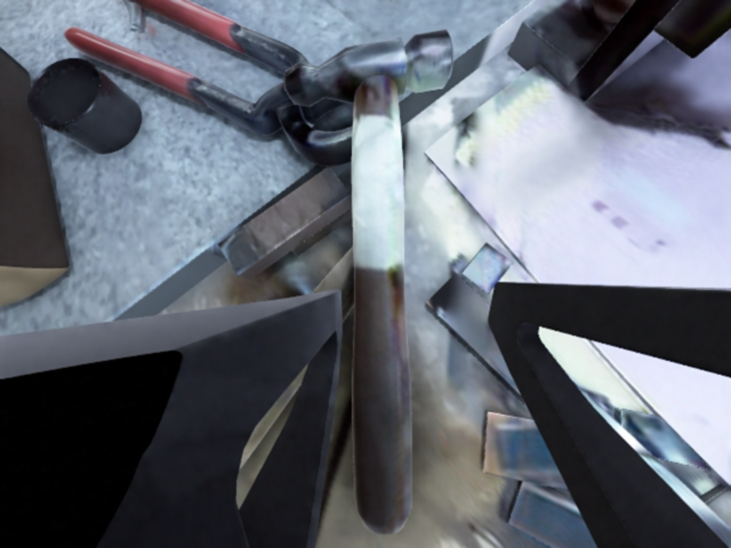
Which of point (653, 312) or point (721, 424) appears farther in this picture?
point (721, 424)

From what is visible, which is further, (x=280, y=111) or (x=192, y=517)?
(x=280, y=111)

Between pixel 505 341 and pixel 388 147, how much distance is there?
8.9 centimetres

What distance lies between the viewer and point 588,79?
14.8cm

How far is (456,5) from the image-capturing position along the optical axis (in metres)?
0.159

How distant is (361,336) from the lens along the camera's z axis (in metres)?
0.115

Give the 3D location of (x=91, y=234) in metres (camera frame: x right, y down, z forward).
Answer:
(-0.161, -0.023, 0.149)

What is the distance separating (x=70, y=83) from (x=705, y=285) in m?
0.382

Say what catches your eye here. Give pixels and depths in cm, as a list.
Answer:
- small metal block (259,239): 13.4 cm
- black ring (103,120): 14.1 cm
- hammer (377,99): 11.0 cm

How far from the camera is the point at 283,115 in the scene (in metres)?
0.132

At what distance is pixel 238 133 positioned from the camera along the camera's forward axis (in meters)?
0.154

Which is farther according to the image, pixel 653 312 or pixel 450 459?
pixel 450 459

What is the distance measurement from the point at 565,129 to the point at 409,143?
9.7cm

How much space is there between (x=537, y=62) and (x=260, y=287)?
0.231m

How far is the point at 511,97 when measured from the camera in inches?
6.45

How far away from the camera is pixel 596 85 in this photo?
0.147 metres

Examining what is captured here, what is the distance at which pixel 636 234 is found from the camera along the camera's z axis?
0.147 meters

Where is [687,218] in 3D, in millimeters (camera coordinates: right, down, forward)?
(184, -32, 145)
